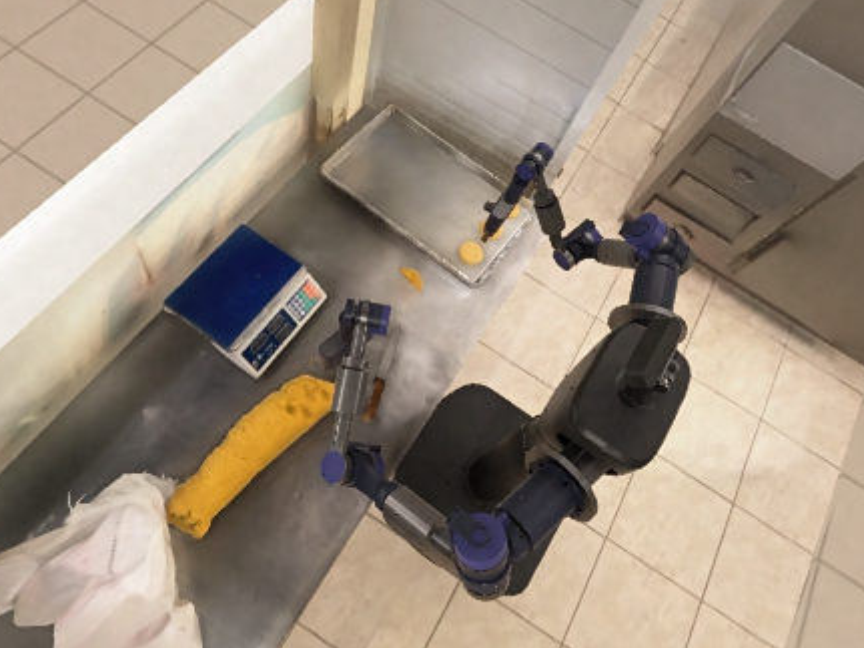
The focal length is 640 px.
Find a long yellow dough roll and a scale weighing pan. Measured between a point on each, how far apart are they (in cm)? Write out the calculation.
Long yellow dough roll: pixel (265, 432), depth ≈ 165.5 cm
Scale weighing pan: pixel (249, 261), depth ≈ 179.7 cm
Offset in the image plane ≈ 45.4 cm
Depth offset = 179.7 − 165.5 = 14.2 cm
Total distance = √(offset in the image plane² + depth offset²) = √(45.4² + 14.2²) = 47.6 cm
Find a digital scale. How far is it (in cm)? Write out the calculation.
Pixel: (269, 334)
Edge pixels: (234, 362), (316, 281)
Span in pixels = √((316 − 234)² + (362 − 281)²) = 115 px
Actual span ≈ 32.8 cm
Distance = focal length × actual span / span in pixels = 640 × 32.8 / 115 = 182.5 cm
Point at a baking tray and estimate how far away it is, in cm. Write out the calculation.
Pixel: (411, 167)
Edge pixels: (354, 134), (509, 248)
Span in pixels = √((509 − 354)² + (248 − 134)²) = 192 px
Actual span ≈ 63.7 cm
Distance = focal length × actual span / span in pixels = 640 × 63.7 / 192 = 212.3 cm
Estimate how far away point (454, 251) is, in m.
2.030
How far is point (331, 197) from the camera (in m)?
2.072
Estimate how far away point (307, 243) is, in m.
1.984
